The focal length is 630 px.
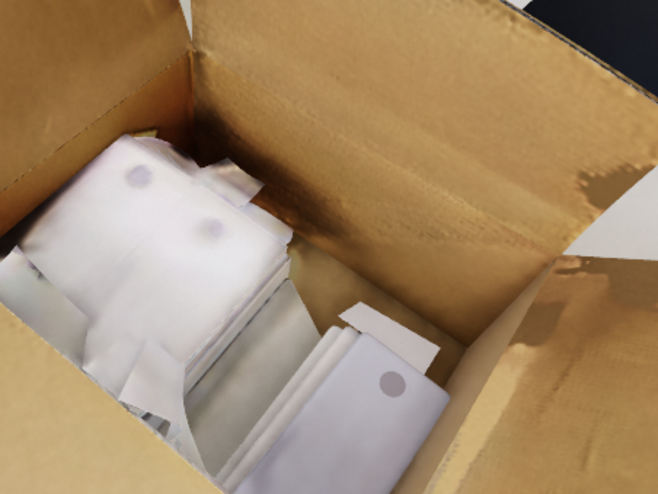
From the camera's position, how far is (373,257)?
523 millimetres

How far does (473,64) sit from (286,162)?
0.633 ft

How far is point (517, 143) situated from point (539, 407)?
5.76 inches

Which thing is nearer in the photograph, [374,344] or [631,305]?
[631,305]

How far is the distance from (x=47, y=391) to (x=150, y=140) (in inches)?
9.06

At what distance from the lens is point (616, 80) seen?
296 millimetres

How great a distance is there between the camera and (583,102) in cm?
32.0

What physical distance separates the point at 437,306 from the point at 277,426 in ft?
0.564

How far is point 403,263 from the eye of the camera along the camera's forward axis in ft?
1.653

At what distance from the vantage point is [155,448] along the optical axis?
0.970 feet

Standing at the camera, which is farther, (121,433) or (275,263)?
(275,263)

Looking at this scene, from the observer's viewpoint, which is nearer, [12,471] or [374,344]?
[12,471]

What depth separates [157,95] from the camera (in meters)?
0.468

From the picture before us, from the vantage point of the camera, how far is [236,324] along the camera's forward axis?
420 millimetres

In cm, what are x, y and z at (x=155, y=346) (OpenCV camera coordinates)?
(-10.6, 6.0, 37.3)

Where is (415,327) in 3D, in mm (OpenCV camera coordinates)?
(72, 68, 535)

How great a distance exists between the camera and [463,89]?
36.7cm

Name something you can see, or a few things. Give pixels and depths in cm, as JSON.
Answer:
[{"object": "white rectangular slab", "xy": [194, 270], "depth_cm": 41.1}]
